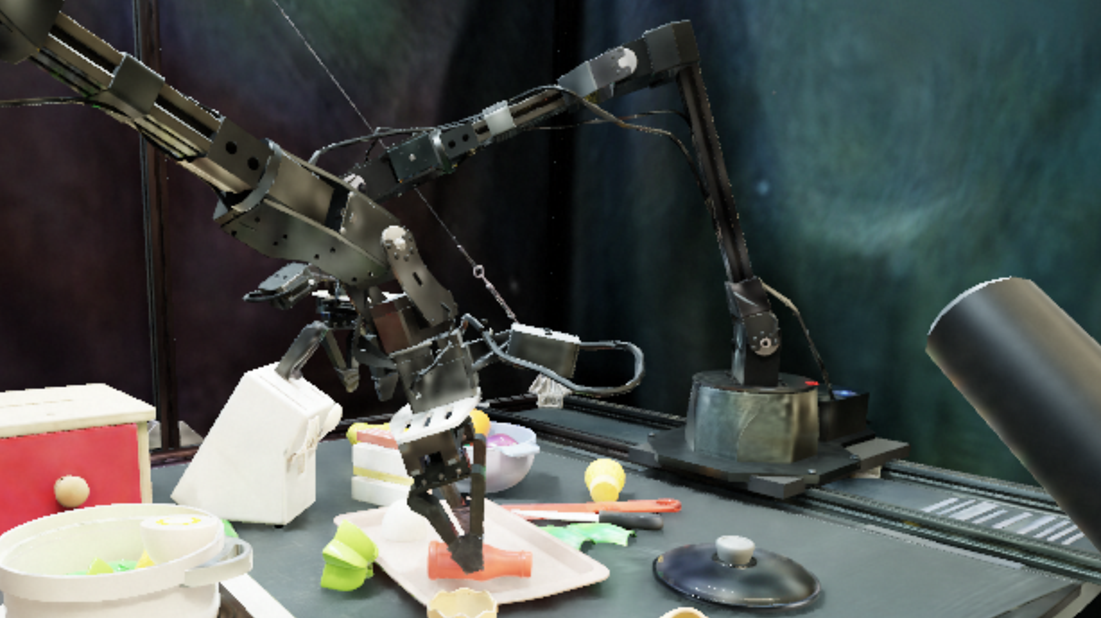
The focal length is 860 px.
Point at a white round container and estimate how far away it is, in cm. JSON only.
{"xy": [78, 608], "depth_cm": 41.3}
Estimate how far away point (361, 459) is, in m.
0.828
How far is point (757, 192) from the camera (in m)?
1.089
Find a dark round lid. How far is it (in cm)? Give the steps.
Pixel: (707, 565)
Endpoints: (656, 558), (821, 590)
Size in the image = sqrt((821 - 656)^2 + (590 - 558)^2) = 168 px
Actual size ≈ 11.7 cm
Depth = focal length * actual size / size in the image = 860 * 11.7 / 168 = 59.9 cm
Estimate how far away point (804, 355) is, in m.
1.086
